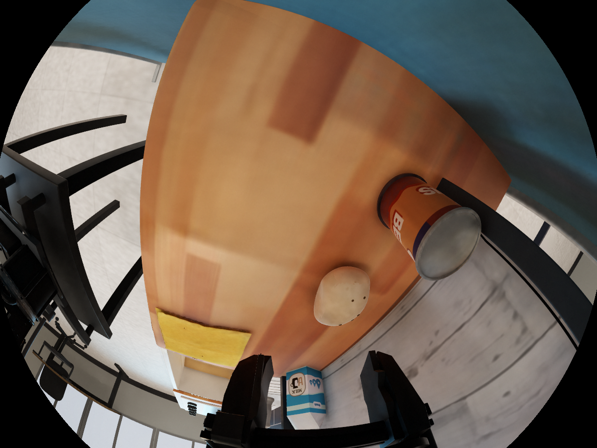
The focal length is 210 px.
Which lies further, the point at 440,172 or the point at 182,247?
the point at 182,247

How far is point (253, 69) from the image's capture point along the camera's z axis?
94 mm

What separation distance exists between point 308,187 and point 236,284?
4.03 inches

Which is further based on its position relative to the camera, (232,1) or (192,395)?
(192,395)

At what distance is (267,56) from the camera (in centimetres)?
9.1

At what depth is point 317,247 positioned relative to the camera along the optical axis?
6.04 inches

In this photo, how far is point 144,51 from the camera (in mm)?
262

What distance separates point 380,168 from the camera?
126 mm

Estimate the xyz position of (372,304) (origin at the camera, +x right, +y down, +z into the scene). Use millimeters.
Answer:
(74, 80, 191)

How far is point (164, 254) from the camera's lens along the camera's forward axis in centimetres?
15.1

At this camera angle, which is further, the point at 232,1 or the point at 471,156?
the point at 471,156

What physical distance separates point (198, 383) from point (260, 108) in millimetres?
685

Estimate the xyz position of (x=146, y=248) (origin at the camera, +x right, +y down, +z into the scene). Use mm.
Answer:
(-131, 21, 148)

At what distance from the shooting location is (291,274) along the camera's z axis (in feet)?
0.54

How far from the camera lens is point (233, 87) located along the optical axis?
0.323 feet

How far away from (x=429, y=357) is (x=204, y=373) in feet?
2.06
